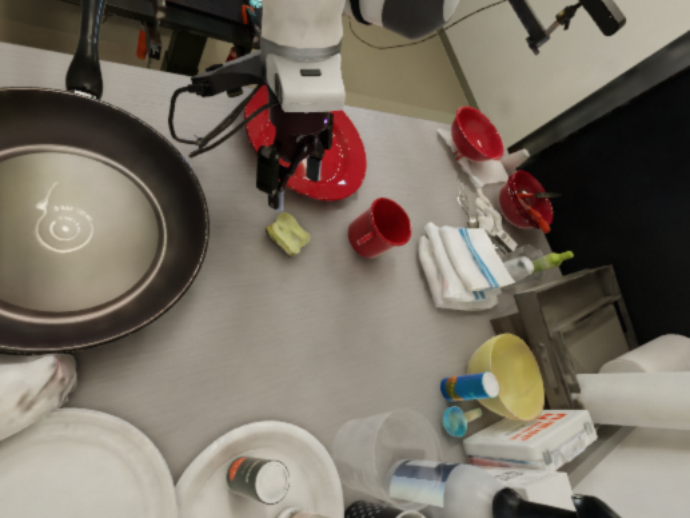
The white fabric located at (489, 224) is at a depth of 96.3 cm.
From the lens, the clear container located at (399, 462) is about 55.5 cm away.
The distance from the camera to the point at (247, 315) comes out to 54.3 cm.
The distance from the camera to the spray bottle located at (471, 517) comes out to 45.9 cm.
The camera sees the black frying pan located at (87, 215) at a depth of 46.0 cm.
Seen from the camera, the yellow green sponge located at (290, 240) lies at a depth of 61.3 cm.
